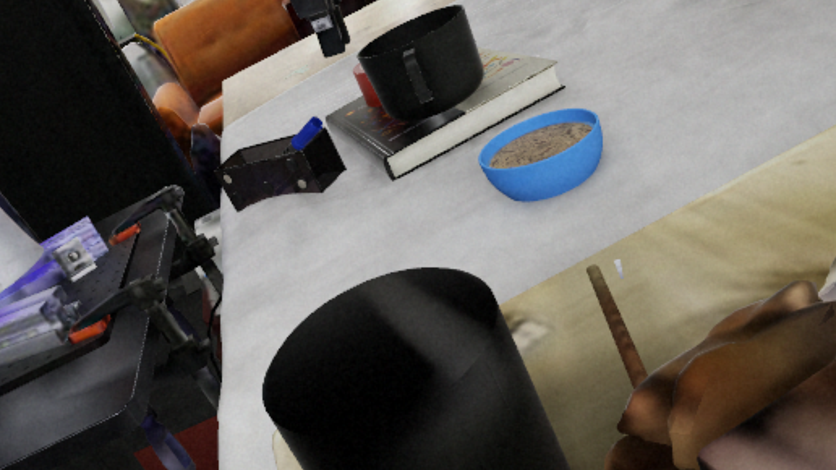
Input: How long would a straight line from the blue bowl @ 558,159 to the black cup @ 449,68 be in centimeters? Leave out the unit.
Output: 25.0
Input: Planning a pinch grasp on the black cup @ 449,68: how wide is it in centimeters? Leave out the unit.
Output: 11.9
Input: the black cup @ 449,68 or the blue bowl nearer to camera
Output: blue bowl
